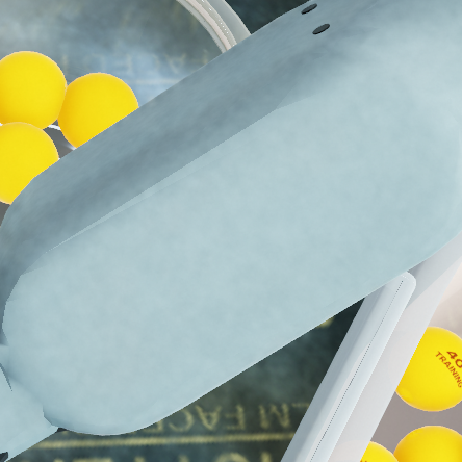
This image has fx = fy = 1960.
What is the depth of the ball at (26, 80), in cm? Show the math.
Physical size ≈ 3.6 cm
Edge pixels: (22, 122), (30, 52)
Size in pixels = √((30 − 22)² + (122 − 52)²) = 70 px
Depth = focal length × physical size / size in pixels = 1960 × 3.6 / 70 = 100.8 cm
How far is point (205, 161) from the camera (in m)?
0.585
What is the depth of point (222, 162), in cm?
58.3
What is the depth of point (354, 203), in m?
0.582
